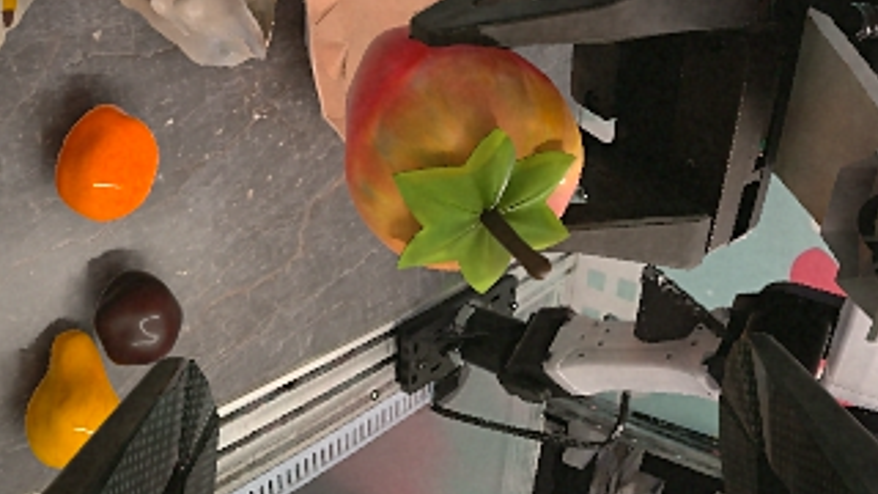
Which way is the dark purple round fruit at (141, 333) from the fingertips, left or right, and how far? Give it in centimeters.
Looks like 17.6 cm to the left.
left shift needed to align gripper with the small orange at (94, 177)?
yes
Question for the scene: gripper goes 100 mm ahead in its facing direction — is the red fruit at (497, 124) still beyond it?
no
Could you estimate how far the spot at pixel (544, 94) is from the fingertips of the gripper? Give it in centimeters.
7.1 cm in a straight line.
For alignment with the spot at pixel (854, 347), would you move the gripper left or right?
The spot at pixel (854, 347)? right.
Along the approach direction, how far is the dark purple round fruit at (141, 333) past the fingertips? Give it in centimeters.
19.5 cm forward.
